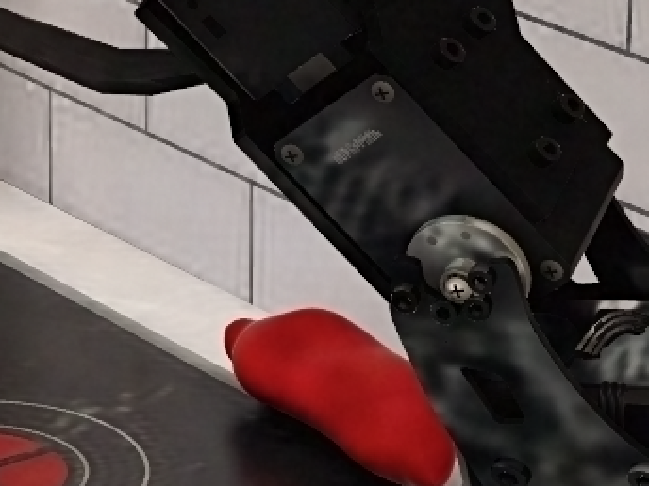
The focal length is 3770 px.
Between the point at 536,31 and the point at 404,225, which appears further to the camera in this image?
the point at 536,31

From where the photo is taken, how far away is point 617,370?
0.62m

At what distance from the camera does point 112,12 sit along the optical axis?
3.461ft

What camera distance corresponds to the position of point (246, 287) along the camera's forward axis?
1.03 metres

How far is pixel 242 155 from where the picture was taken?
1018 mm

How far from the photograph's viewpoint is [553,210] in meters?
0.60

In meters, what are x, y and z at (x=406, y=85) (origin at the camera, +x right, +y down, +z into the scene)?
(0.013, -0.025, 0.592)

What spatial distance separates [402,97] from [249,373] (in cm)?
34.6

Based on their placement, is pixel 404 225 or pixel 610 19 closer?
pixel 404 225

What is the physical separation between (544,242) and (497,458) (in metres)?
0.04

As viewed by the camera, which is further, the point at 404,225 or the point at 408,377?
the point at 408,377

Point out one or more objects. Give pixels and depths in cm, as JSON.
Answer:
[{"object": "red chili", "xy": [332, 379], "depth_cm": 91.3}]

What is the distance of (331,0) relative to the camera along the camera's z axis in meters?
0.59

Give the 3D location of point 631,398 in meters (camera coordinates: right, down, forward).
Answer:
(0.050, 0.025, 0.615)

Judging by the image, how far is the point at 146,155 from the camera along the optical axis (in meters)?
1.06

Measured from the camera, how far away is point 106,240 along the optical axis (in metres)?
1.08

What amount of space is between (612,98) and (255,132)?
0.954 feet

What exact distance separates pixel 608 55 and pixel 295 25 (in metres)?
0.30
